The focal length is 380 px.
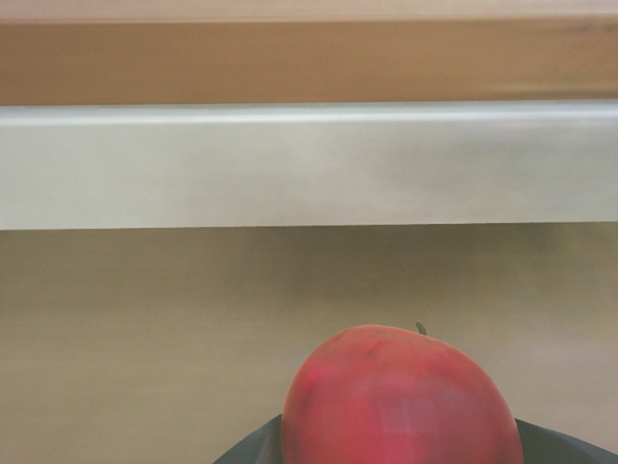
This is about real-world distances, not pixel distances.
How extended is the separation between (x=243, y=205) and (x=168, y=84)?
0.196 feet

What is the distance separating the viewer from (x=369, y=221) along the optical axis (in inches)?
7.14

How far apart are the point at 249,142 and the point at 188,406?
0.176 m

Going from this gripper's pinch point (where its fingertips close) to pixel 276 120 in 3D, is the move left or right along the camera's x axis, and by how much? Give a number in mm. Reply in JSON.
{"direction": "left", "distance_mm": 41}

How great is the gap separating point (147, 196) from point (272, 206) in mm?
54

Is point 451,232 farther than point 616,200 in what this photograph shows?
Yes

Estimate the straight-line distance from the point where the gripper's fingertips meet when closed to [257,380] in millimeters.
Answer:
121

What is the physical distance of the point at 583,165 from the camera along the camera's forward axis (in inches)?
6.10

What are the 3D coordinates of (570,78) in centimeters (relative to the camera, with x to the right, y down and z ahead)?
(8.9, -5.2, 13.0)

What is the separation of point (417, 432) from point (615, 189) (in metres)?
0.144

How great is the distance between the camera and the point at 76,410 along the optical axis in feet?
0.768

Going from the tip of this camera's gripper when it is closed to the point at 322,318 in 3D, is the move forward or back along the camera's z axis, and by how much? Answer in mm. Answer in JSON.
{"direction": "forward", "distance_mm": 127}

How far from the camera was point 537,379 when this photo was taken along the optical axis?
0.802 ft

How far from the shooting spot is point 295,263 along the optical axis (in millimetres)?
297

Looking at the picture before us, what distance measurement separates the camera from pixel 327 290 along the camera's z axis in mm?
283

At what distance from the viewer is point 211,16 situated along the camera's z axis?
11.3 centimetres

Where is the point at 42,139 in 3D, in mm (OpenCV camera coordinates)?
(-98, -34, 141)

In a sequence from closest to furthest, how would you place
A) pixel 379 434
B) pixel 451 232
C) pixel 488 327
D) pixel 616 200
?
1. pixel 379 434
2. pixel 616 200
3. pixel 488 327
4. pixel 451 232

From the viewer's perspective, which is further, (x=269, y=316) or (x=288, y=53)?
(x=269, y=316)

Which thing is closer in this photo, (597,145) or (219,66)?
(219,66)

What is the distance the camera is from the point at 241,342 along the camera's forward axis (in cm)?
25.9

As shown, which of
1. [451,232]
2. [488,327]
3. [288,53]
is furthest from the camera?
[451,232]

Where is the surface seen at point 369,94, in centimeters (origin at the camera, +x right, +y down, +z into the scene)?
(2.1, -4.8, 13.3)

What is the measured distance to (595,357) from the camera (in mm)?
253

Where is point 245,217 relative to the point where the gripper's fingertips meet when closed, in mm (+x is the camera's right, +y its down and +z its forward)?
(-59, -82, 35)

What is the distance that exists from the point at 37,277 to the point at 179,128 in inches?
9.15

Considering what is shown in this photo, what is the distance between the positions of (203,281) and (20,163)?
15.6 cm
